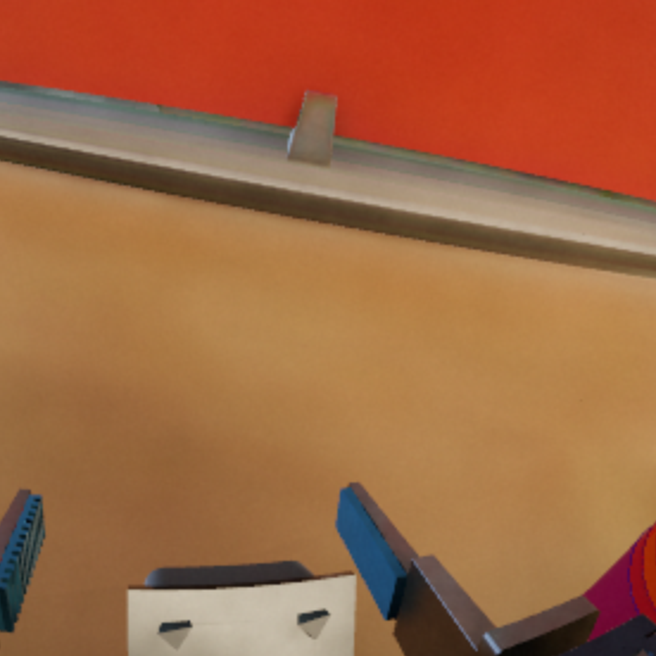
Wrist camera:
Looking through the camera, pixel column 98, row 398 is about 13.7 inches away.
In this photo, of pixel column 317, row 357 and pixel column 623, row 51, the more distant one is pixel column 623, row 51.
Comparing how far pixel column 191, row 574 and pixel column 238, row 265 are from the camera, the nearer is pixel column 191, row 574.
